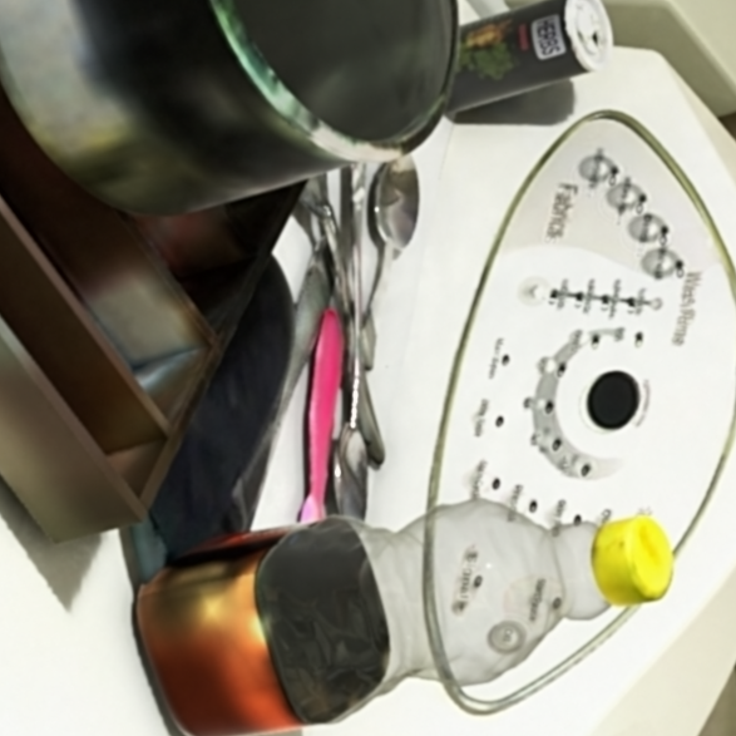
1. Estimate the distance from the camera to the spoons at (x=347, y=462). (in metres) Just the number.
2.57
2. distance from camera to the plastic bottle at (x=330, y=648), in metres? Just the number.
2.35
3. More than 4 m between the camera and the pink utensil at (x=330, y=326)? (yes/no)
No.
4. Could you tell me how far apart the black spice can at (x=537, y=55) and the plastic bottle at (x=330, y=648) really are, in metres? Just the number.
0.43
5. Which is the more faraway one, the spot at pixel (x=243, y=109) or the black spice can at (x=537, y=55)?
black spice can at (x=537, y=55)
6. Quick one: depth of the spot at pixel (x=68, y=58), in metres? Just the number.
2.27
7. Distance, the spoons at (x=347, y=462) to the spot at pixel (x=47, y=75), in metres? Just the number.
0.36
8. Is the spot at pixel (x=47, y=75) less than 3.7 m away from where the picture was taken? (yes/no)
Yes.
